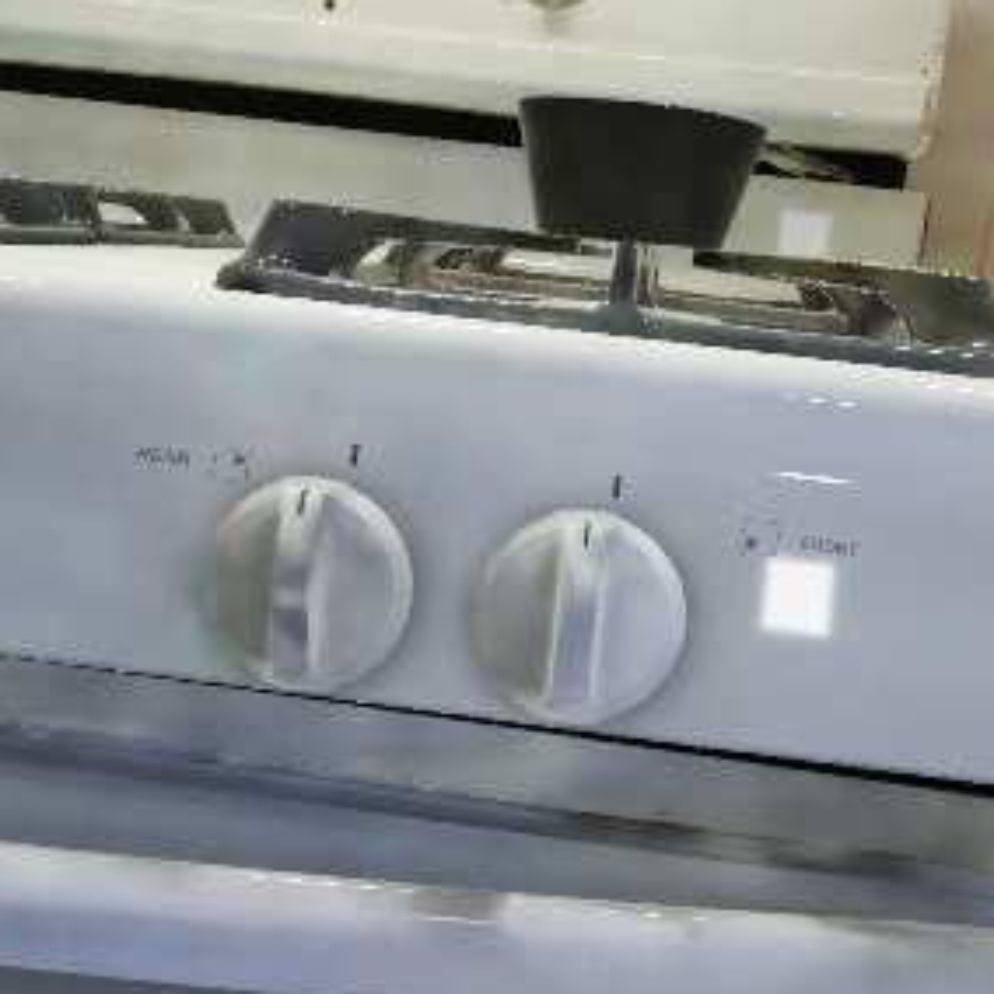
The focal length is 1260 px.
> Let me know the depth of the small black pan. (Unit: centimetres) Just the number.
44.3
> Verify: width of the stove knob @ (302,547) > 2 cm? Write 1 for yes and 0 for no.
1
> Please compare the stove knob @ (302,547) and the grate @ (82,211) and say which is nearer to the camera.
stove knob
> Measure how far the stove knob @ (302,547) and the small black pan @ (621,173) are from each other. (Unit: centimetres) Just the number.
20.3
